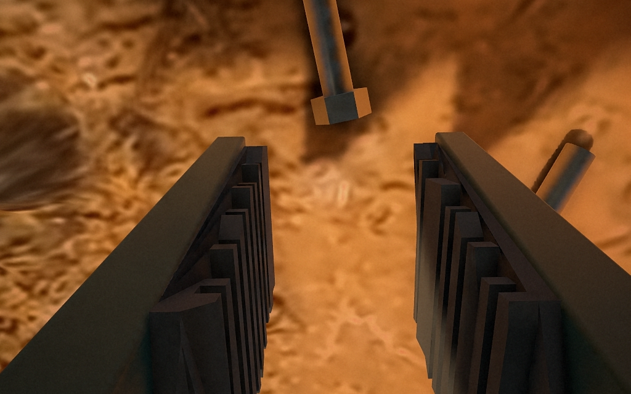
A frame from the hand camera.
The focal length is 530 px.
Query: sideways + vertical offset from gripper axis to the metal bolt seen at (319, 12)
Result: Aligning the claw with the metal bolt seen at (319, 12) in the gripper's frame takes 0.4 centimeters to the left and 2.7 centimeters up.
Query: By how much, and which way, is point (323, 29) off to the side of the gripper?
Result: Measured left/right from the fingertips, point (323, 29) sits 0.3 centimeters to the left.
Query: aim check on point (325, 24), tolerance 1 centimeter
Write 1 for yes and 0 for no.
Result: 0
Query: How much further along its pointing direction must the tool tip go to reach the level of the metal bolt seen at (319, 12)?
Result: The gripper's remaining advance to be level with the metal bolt seen at (319, 12) is 2.9 centimeters.
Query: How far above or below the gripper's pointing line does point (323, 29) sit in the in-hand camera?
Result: In the wrist view, the vertical jog that puts the tool tip in line with point (323, 29) is 2.4 centimeters up.
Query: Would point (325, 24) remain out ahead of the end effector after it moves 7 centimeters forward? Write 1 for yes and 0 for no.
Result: 0
